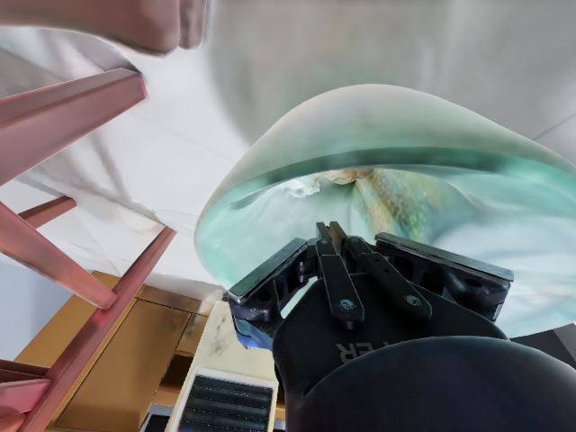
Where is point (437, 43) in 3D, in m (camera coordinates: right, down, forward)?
(0.163, -0.187, 0.196)

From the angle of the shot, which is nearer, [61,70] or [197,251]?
[197,251]

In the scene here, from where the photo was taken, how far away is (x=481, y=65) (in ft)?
0.668

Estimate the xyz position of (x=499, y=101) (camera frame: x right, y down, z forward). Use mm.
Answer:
(262, -143, 224)

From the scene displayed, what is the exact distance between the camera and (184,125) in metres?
0.309

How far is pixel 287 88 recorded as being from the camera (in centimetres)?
24.7

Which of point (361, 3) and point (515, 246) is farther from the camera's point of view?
point (361, 3)

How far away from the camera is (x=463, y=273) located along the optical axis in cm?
8.6

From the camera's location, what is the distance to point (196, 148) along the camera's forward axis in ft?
1.114

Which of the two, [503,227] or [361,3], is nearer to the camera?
[503,227]

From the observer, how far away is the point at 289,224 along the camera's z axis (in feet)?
0.905

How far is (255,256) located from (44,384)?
1.344ft

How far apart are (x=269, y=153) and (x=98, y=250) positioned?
1.116 meters

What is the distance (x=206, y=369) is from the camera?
0.709 metres

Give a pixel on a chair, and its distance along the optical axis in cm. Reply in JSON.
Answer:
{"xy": [22, 392], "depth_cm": 24.9}

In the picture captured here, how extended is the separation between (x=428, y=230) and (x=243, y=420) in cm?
94.7

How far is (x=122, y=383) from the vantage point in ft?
2.857

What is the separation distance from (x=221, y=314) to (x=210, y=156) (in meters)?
0.772
